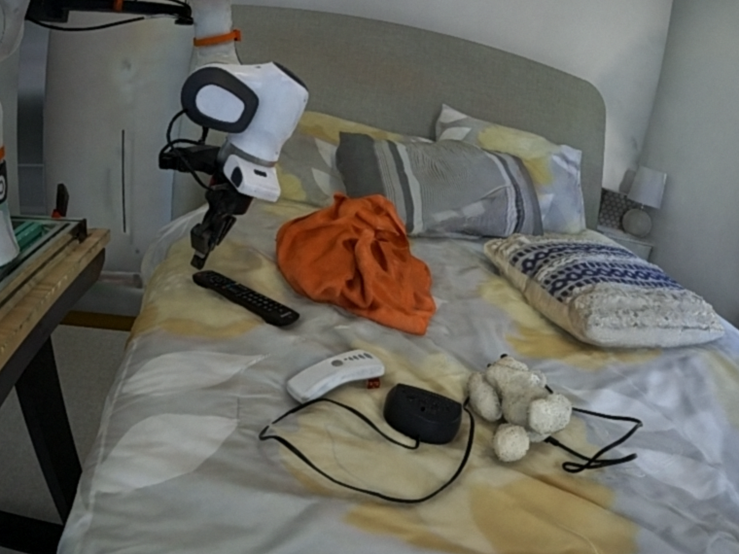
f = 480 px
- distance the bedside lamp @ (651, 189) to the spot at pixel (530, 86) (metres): 0.73
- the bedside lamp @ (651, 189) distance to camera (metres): 1.88
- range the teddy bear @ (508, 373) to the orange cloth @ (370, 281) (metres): 0.27
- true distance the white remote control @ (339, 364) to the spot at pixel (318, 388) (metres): 0.05
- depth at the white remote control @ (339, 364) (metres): 0.62
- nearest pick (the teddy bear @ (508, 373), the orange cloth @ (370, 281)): teddy bear
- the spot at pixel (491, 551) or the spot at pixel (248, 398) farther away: spot at pixel (248, 398)
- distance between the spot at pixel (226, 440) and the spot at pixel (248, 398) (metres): 0.09
